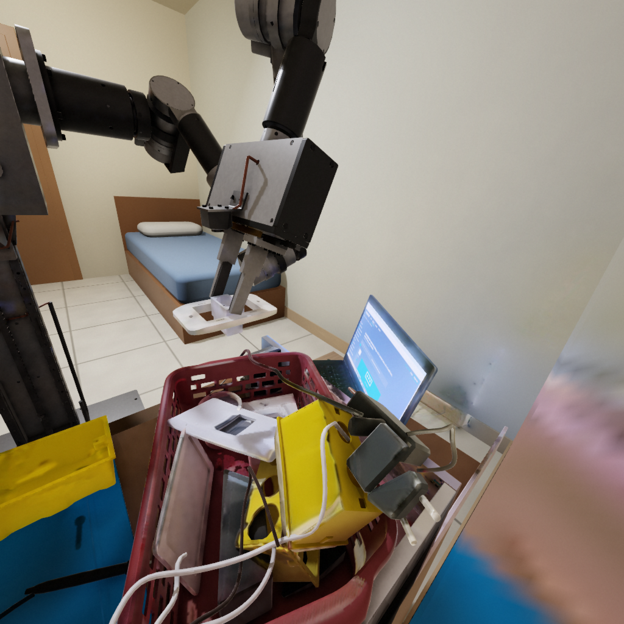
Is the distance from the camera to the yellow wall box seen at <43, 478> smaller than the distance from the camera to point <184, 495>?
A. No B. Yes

A. No

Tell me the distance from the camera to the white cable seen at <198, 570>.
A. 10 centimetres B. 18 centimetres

B. 18 centimetres

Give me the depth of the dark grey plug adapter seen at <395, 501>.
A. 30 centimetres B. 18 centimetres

B. 18 centimetres

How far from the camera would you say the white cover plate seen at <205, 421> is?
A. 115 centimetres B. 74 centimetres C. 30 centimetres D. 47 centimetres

C. 30 centimetres

